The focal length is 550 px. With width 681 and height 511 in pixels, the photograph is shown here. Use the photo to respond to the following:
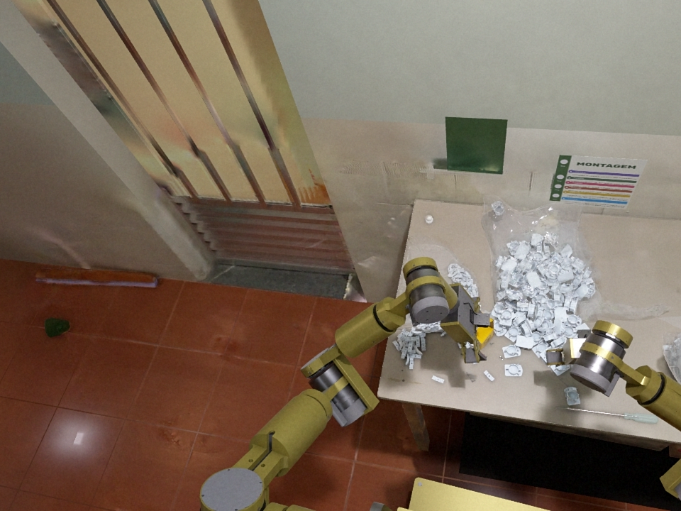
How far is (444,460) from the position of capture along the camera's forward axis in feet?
6.645

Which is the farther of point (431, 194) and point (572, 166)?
point (431, 194)

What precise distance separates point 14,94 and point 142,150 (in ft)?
1.347

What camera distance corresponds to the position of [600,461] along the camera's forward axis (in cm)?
190.7

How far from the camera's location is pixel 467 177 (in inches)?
59.25

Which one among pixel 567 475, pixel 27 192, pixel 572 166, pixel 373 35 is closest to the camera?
pixel 373 35

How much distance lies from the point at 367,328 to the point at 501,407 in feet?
1.679

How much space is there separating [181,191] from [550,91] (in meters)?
1.466

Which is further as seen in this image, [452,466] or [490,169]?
[452,466]

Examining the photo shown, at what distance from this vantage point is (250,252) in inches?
99.08

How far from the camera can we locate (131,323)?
2.605m

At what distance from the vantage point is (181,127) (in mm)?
1777

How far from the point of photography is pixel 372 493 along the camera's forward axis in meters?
2.021

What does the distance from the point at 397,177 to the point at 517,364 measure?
621mm

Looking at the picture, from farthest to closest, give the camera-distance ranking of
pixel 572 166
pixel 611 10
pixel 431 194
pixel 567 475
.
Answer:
1. pixel 567 475
2. pixel 431 194
3. pixel 572 166
4. pixel 611 10

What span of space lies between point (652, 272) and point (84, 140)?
5.667 feet

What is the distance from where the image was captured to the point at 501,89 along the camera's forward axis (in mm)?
1206

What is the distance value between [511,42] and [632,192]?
58.6 centimetres

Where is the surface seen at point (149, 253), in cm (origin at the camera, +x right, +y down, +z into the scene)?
(-83.5, -1.1, 247.0)

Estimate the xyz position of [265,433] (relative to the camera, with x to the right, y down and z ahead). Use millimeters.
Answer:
(-122, 292, 908)

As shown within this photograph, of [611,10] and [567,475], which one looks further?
[567,475]

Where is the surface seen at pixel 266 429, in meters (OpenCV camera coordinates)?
(-0.122, 0.289, 0.919)

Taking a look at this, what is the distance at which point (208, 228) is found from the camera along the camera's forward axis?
238.7 cm
